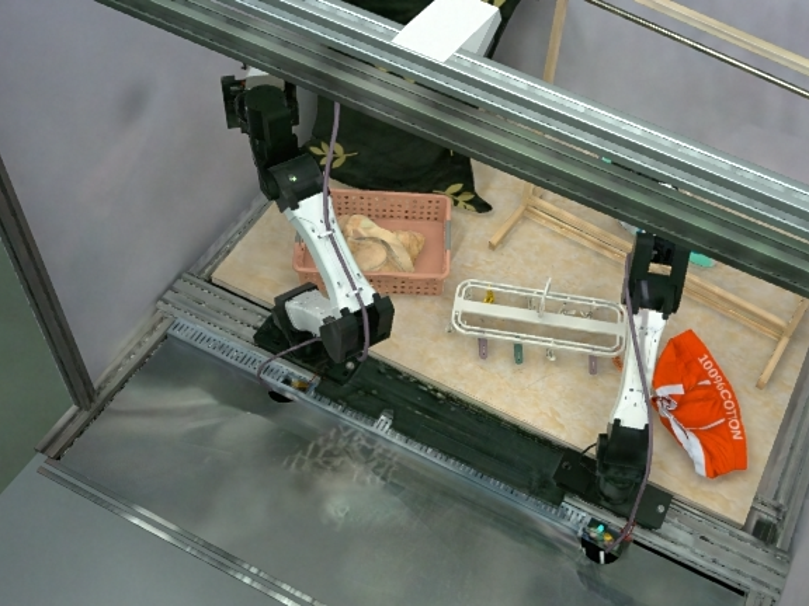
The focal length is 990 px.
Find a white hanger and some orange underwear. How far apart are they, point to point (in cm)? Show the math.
White hanger: at (462, 302), depth ≈ 184.9 cm
Orange underwear: at (702, 399), depth ≈ 183.7 cm
Gap in the image plane ≈ 48.0 cm
Depth gap = 184.9 - 183.7 = 1.2 cm
Total distance = √(gap in the image plane² + depth gap²) = √(48.0² + 1.2²) = 48.0 cm
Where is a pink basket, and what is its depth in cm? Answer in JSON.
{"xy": [438, 243], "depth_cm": 202.2}
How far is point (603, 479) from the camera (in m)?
1.658
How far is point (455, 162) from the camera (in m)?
2.048
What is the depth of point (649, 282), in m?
1.626
